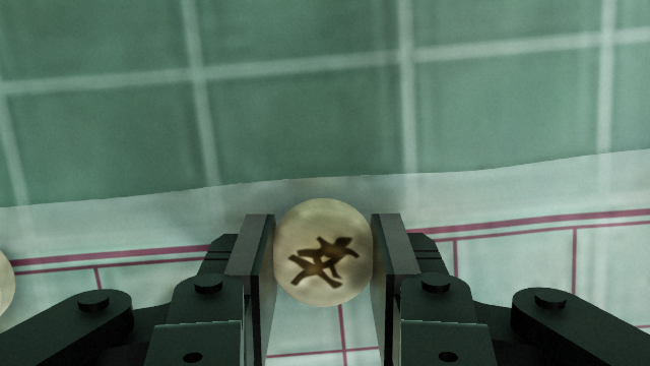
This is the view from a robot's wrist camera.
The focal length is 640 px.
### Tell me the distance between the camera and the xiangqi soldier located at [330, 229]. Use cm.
Approximately 14.7 centimeters.

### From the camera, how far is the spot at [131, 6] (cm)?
Approximately 14.5 centimeters.

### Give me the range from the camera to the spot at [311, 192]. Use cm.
Approximately 15.7 centimeters.

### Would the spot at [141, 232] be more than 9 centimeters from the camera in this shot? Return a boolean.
True

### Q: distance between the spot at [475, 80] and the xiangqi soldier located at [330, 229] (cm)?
Approximately 4.9 centimeters.

